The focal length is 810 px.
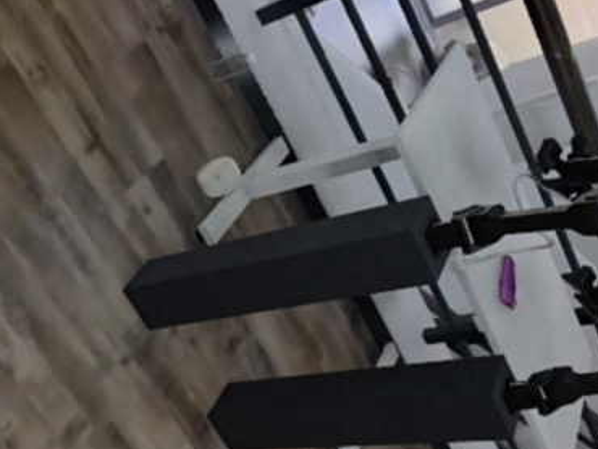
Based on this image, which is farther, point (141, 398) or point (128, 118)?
point (128, 118)

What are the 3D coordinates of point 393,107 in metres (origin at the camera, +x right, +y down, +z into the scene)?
(0.321, -0.397, 2.753)

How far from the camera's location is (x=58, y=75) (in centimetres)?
213.5

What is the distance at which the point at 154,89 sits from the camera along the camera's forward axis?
7.956ft

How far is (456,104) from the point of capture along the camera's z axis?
226.5 cm

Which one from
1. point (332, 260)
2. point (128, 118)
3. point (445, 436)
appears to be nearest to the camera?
point (332, 260)

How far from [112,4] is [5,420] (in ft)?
3.967

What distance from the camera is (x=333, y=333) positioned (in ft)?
9.739

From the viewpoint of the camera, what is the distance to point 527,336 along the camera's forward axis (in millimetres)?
2366

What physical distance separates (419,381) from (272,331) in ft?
2.496

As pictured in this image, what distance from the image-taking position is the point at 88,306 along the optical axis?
6.760 ft

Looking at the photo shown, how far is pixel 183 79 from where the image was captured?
254.4 cm

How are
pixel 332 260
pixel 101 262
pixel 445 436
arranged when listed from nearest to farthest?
pixel 332 260 < pixel 445 436 < pixel 101 262

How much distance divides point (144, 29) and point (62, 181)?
0.620m

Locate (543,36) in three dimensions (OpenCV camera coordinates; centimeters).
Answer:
(72.5, -55.7, 240.0)

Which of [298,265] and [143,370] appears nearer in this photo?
[298,265]

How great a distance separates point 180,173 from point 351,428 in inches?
35.70

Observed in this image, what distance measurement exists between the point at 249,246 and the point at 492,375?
2.145ft

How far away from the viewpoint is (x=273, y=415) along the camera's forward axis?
220.5cm

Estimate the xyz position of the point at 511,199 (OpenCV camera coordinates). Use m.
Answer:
(0.647, -0.076, 2.476)

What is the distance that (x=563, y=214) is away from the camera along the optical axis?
5.064 feet

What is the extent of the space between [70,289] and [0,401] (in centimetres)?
32.9

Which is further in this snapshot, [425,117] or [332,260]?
[425,117]
